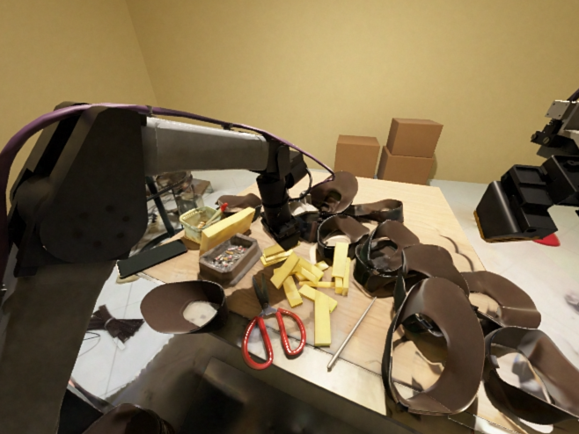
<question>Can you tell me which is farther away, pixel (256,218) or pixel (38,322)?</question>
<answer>pixel (256,218)</answer>
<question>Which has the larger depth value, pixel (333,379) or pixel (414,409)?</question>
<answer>pixel (333,379)</answer>
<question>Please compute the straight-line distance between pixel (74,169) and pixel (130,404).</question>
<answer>approximately 89.6cm</answer>
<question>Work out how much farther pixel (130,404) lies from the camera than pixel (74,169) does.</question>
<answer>approximately 55.6cm</answer>
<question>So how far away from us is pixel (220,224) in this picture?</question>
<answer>approximately 59.5cm</answer>
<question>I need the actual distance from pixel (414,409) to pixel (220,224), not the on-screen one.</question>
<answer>approximately 54.5cm</answer>
